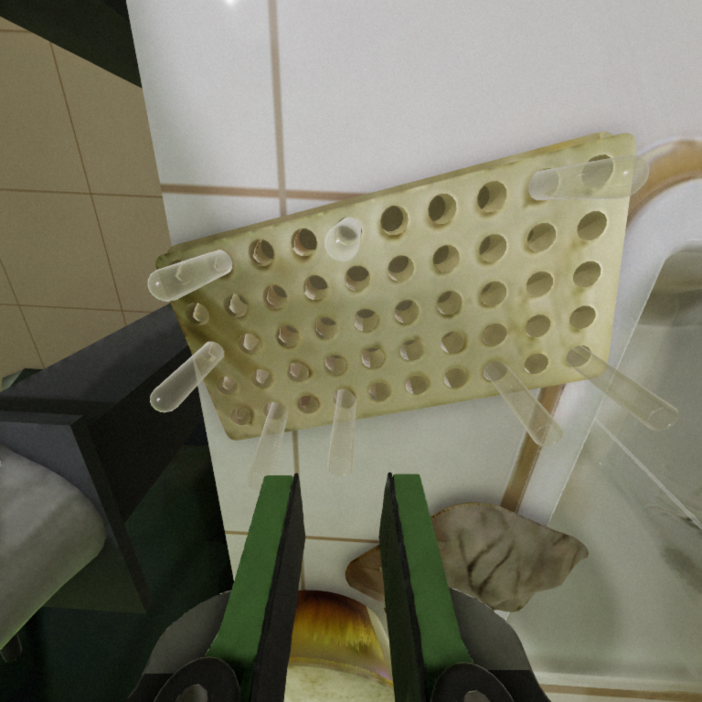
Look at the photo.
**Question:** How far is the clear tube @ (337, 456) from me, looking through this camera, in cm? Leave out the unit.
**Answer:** 13.5

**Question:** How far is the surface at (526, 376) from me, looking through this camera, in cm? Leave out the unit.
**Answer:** 17.3

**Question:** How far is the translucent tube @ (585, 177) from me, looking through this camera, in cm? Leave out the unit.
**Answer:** 10.1

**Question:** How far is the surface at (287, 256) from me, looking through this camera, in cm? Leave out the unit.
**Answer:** 15.1

